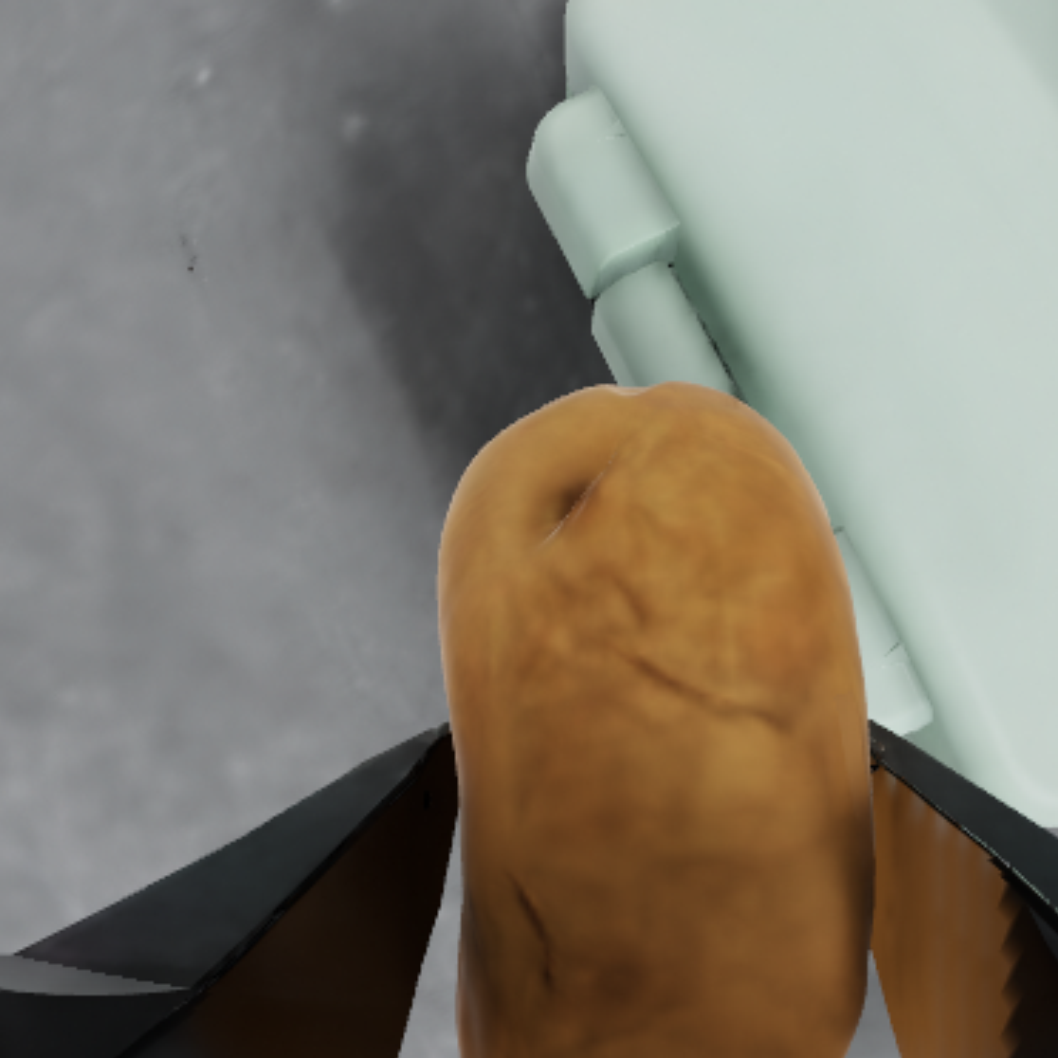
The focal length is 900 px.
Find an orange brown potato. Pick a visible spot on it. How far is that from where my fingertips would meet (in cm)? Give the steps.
Where the fingertips would meet: at (649, 766), depth ≈ 10.9 cm
Orange brown potato: at (641, 902), depth ≈ 7.8 cm
Ahead = object depth - fingertip depth = 7.8 - 10.9 = -3.1 cm
Right of the fingertips ≈ 0.0 cm
Down from the fingertips ≈ 0.7 cm
Distance = √(ahead² + right² + down²) = √((-3.1)² + 0.0² + 0.7²) = 3.2 cm
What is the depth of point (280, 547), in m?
0.277
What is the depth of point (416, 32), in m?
0.283
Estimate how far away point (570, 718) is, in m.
0.082
